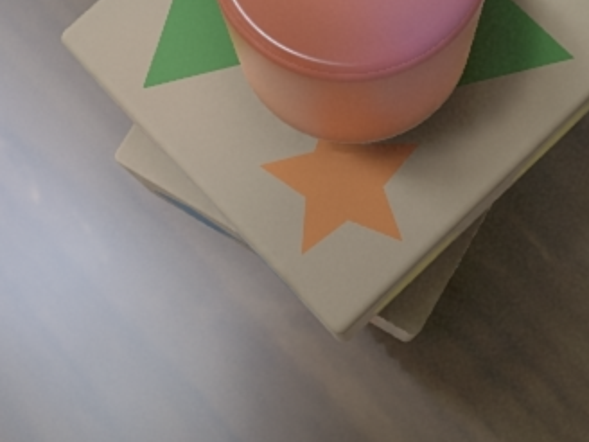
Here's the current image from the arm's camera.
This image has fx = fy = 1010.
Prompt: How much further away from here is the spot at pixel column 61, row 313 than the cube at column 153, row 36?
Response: 4.6 cm

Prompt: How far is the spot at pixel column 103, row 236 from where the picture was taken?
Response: 16.5 cm

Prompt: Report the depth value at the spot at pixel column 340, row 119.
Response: 10.4 cm

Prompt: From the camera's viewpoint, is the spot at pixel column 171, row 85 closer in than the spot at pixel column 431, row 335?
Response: Yes

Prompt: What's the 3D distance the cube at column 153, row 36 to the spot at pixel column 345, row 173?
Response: 2.8 cm

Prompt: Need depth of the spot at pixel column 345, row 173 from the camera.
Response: 11.4 cm

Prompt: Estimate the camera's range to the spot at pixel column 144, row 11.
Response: 11.8 cm

